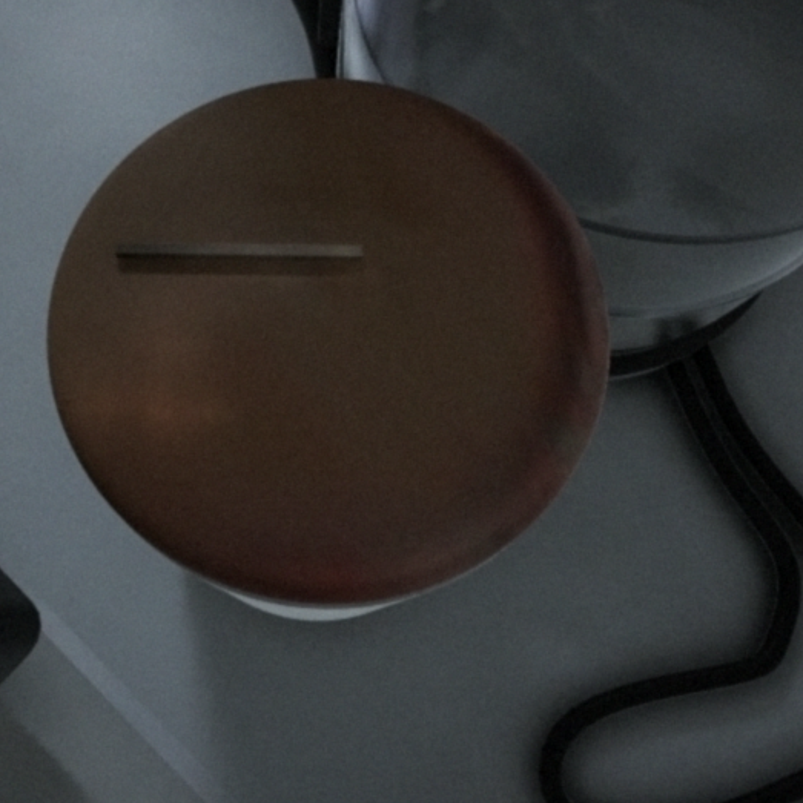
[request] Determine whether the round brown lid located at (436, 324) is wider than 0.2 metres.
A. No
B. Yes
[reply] A
